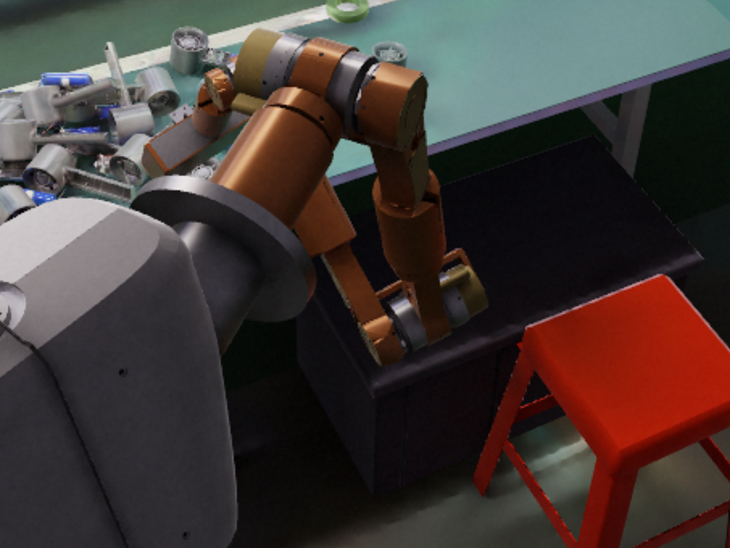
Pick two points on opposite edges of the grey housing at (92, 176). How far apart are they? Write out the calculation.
Real size ≈ 13.1 cm
Endpoints: (29, 164), (128, 184)
Size in the image = √((128 - 29)² + (184 - 164)²) = 101 px
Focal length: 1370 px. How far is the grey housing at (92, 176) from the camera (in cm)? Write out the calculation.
Distance from the camera = focal length · real size / size in the image = 1370 · 13.1 / 101 = 177.7 cm
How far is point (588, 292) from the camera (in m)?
2.342
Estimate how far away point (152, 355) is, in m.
0.964
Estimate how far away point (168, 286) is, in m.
0.968
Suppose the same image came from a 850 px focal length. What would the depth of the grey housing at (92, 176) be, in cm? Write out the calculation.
Distance from the camera = focal length · real size / size in the image = 850 · 13.1 / 101 = 110.2 cm
